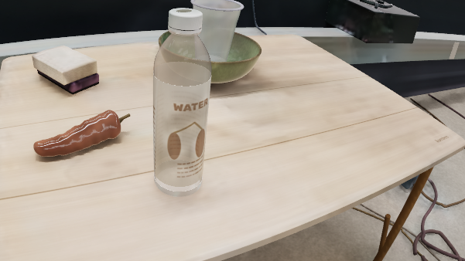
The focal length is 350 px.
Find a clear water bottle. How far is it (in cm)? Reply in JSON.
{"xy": [182, 169], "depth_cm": 37.3}
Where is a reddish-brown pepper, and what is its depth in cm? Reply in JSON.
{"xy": [58, 144], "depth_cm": 41.8}
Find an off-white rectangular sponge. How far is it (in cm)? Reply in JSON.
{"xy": [70, 60], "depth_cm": 57.8}
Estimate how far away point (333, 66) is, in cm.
83.5
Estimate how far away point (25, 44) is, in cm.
80.9
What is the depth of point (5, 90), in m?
0.55
